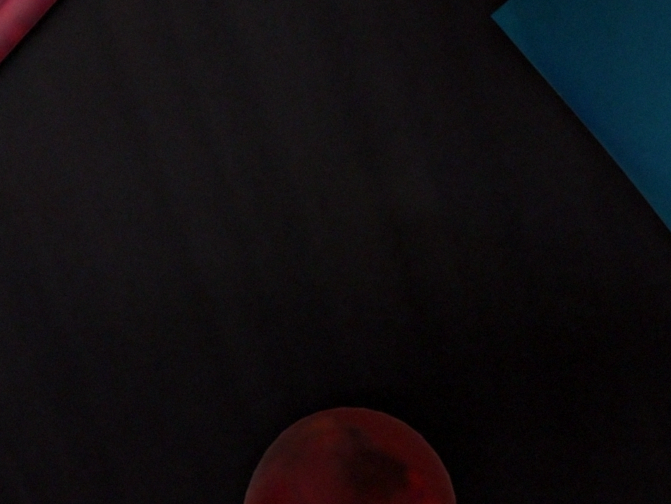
camera-to-red ball at pixel column 312, row 486 distance (metres): 0.12
camera-to-surface at column 295, row 258 distance (metres): 0.14
camera-to-surface at column 471, row 355 distance (metres): 0.14
camera-to-surface at column 451, row 27 distance (metres): 0.13
camera-to-surface at column 137, row 39 distance (metres): 0.13
